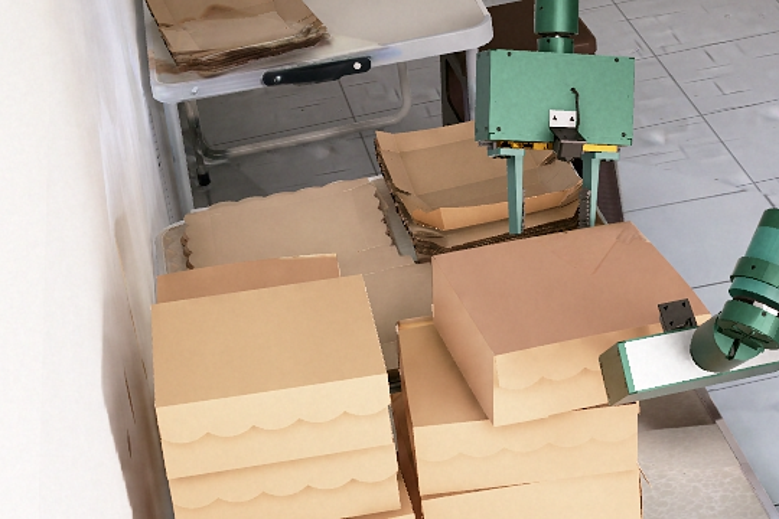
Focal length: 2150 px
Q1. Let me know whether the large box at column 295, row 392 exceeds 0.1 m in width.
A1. Yes.

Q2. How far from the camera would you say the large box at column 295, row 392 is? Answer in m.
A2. 1.87

